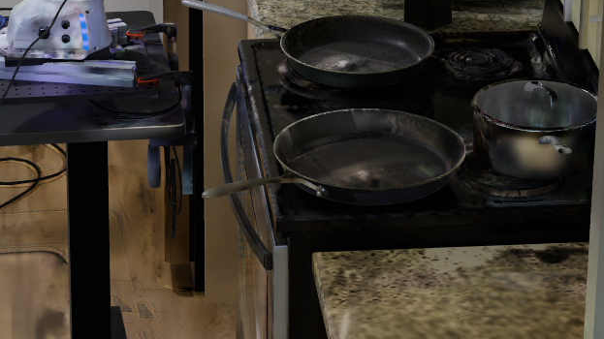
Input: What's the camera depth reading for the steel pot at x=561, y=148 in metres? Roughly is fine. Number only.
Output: 4.2
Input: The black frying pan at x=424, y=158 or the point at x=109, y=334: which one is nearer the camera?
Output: black frying pan at x=424, y=158
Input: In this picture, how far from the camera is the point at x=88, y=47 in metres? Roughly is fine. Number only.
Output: 5.2
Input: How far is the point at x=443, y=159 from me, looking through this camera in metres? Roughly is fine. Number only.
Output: 4.5
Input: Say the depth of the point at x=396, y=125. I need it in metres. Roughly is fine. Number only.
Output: 4.6
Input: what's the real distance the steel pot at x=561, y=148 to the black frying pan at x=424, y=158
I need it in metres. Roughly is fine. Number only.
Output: 0.4
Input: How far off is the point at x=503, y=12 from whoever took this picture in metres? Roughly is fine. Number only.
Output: 5.3
